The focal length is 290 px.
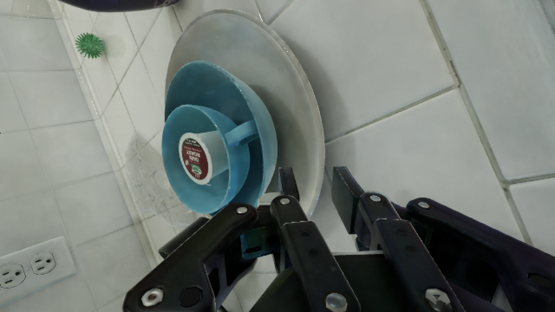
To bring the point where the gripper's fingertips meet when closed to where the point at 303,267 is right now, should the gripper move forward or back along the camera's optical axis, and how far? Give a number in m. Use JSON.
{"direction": "back", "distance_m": 0.090}

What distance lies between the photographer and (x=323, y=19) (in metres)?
0.214

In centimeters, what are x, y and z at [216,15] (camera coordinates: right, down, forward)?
(-5.0, -11.6, 24.2)

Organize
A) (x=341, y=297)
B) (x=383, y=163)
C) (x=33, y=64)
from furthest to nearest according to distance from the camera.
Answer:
1. (x=33, y=64)
2. (x=383, y=163)
3. (x=341, y=297)

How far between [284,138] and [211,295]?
0.627ft

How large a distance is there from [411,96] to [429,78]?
15mm

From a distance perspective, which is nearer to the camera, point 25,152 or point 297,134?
point 297,134

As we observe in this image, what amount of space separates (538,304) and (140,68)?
0.468 meters

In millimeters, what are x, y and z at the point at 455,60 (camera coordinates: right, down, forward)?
(101, -54, 166)

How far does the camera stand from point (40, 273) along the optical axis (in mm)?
462

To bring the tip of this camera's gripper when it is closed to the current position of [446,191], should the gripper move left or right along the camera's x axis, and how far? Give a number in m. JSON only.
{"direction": "right", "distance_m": 0.088}

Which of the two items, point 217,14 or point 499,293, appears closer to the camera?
point 499,293

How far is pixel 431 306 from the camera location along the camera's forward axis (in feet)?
0.229

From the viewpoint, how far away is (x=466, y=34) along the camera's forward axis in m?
0.159

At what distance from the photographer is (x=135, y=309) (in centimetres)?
7.3

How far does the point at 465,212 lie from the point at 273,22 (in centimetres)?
20.0

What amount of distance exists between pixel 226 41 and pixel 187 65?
4.5cm

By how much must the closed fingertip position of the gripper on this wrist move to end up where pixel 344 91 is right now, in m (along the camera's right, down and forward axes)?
(0.030, -0.063, 0.045)

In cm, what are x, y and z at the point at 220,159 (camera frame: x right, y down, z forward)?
(-5.1, 0.4, 26.4)

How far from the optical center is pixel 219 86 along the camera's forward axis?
0.927 feet

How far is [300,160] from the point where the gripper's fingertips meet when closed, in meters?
0.081

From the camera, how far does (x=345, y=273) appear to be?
89mm

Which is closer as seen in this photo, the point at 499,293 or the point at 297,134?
the point at 499,293

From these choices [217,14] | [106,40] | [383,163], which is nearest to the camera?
[383,163]

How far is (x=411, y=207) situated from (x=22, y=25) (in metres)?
0.739

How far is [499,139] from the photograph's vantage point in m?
0.161

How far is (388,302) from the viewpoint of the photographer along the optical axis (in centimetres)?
7.8
